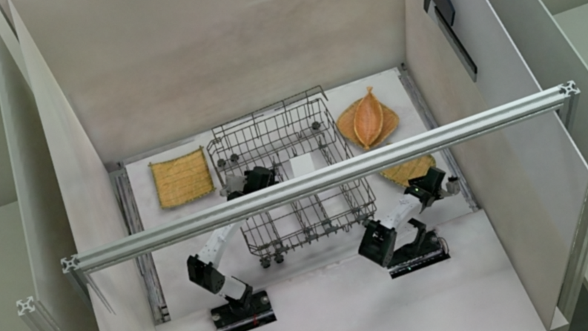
Q1. Camera distance of point <279, 10>?
A1. 3.21m.

Q2. What is the distance between the orange leaf shaped plate at <371, 108> and the wire dish rack at <220, 164>, measured point to point?
A2. 0.60m.

Q3. Tell me which of the wire dish rack at <220, 164> and point <461, 1> sits nearer to the lens.
A3. Point <461, 1>.

Q4. Has point <482, 280> got more than 4.3m of space between it and the camera?
A4. No.

Q5. Along the viewing direction, how far away is the orange leaf shaped plate at <371, 108>?
A5. 3.50m.

Q6. Point <486, 125> and the yellow woven square plate at <185, 180>: which is further from the camera?
A6. The yellow woven square plate at <185, 180>.

Q7. Find the depth of point <415, 110>.
A7. 3.50m.

Q8. So how far is the yellow woven square plate at <185, 180> from point <279, 10>?
A8. 0.73m.

